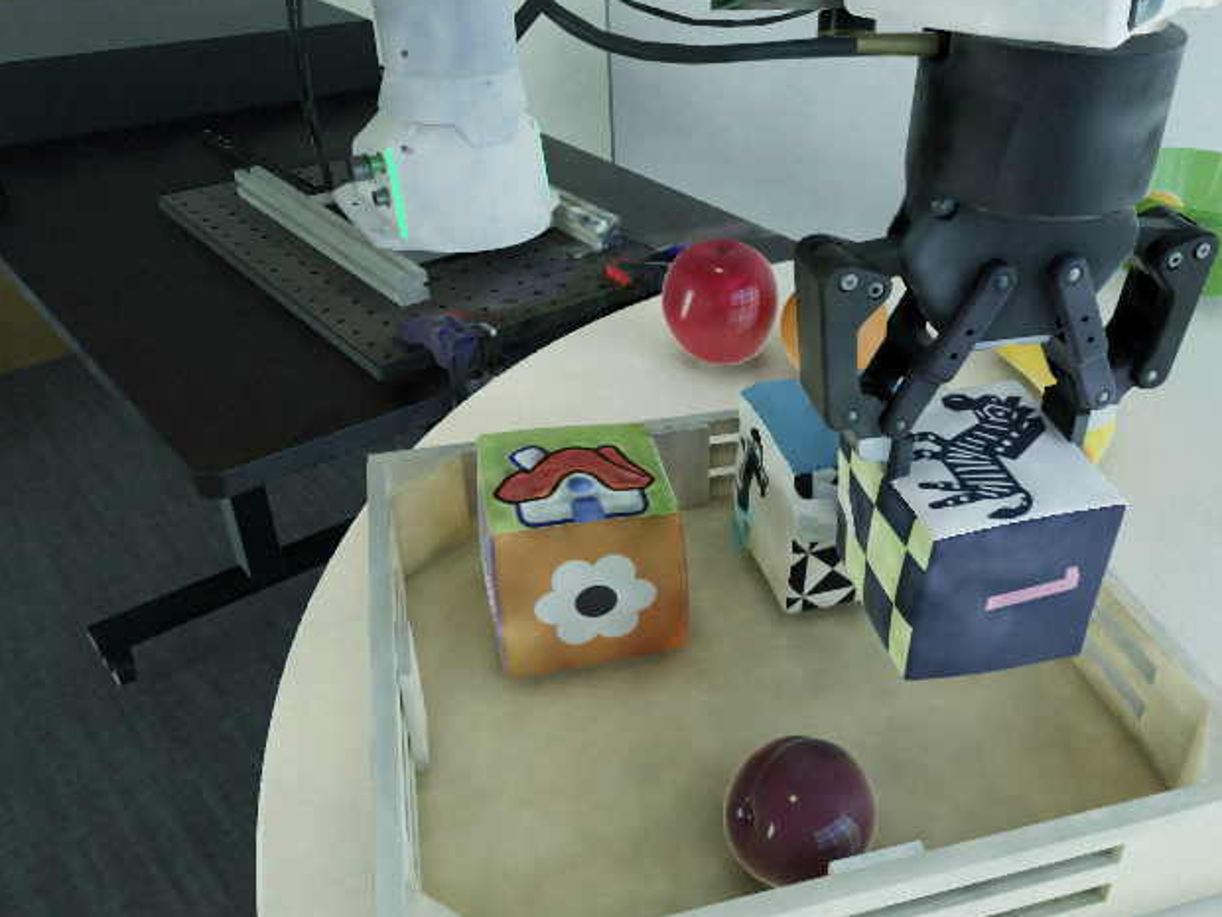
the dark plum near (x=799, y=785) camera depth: 0.352 metres
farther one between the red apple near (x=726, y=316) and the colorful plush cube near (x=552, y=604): The red apple
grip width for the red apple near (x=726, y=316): 0.074 metres
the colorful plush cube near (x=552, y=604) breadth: 0.080 metres
